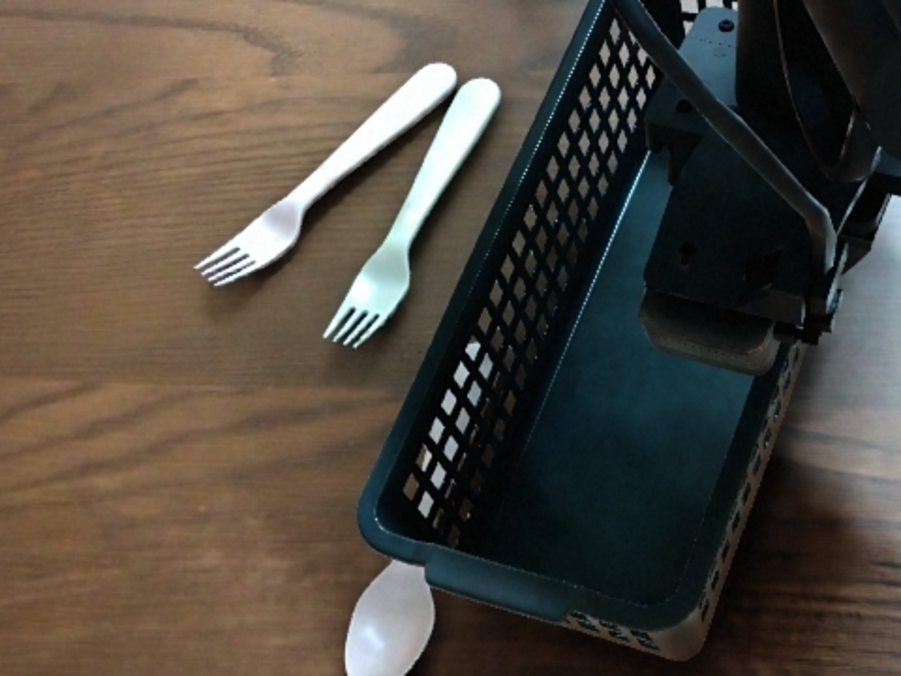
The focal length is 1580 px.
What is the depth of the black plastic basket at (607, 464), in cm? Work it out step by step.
Physical size ≈ 13.5 cm
Edge pixels: (464, 268), (784, 414)
Size in pixels = √((784 - 464)² + (414 - 268)²) = 352 px
Distance = focal length × physical size / size in pixels = 1580 × 13.5 / 352 = 60.6 cm
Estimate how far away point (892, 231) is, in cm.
68.1
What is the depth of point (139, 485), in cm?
70.1
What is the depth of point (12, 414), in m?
0.74
